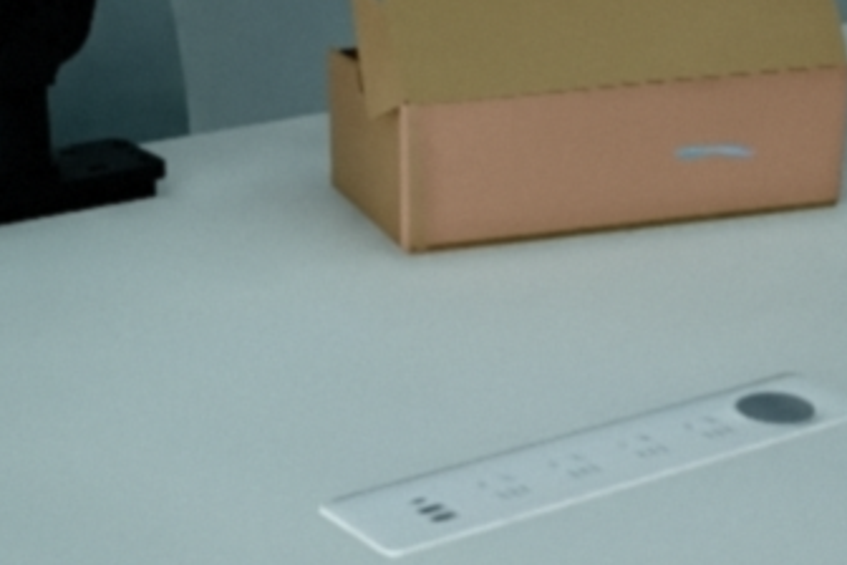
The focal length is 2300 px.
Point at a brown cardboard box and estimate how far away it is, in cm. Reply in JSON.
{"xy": [704, 26], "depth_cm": 141.0}
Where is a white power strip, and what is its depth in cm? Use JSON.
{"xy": [502, 493], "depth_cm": 105.9}
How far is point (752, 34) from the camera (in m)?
1.418
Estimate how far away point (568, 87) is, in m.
1.370
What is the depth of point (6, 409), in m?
1.148
